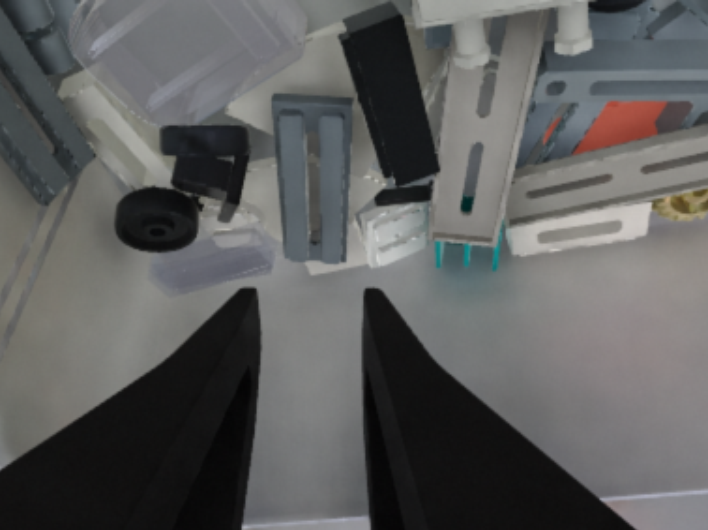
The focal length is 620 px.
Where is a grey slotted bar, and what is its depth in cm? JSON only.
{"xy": [336, 130], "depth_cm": 12.2}
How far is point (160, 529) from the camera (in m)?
0.060
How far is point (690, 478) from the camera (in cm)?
11.6
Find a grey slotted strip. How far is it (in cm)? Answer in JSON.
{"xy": [697, 92], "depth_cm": 11.6}
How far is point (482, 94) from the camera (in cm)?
12.8
